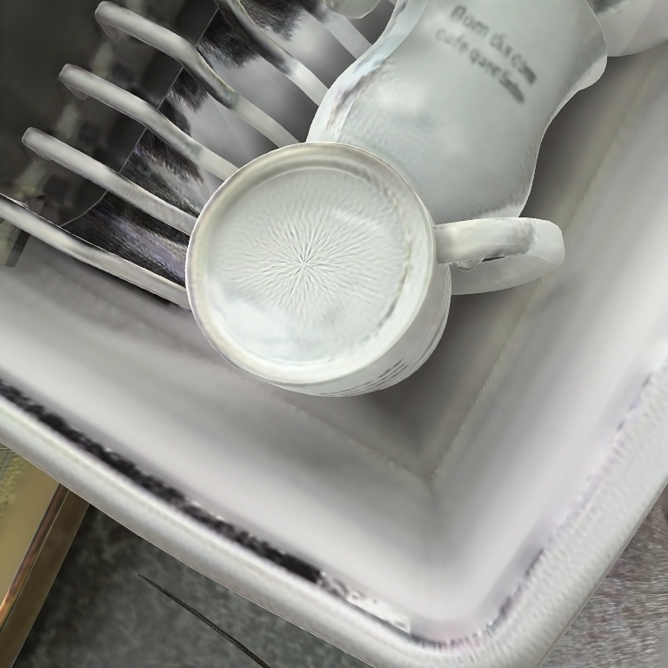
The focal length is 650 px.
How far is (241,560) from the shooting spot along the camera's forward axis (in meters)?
0.16

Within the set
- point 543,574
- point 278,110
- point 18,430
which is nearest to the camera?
point 543,574

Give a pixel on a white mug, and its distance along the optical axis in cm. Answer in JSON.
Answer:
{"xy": [314, 238], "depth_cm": 18.7}

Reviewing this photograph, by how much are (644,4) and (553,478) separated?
0.18 m

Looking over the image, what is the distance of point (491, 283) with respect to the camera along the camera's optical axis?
0.830 ft

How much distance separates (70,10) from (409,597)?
22.9 cm

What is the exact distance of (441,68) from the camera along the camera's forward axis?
208 mm

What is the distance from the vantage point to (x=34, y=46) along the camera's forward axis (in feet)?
0.75

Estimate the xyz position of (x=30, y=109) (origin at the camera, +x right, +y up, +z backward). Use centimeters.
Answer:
(-11.3, 8.3, -24.1)

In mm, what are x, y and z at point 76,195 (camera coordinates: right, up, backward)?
(-110, 59, -278)

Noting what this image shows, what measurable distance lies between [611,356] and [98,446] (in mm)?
135

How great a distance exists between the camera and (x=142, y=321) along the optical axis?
0.29 m

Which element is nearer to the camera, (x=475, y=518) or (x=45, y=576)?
(x=475, y=518)

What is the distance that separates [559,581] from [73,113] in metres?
0.24

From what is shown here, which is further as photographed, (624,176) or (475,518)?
(624,176)

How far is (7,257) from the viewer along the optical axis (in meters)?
0.27

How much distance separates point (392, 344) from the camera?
0.18m

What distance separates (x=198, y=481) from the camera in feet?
0.57
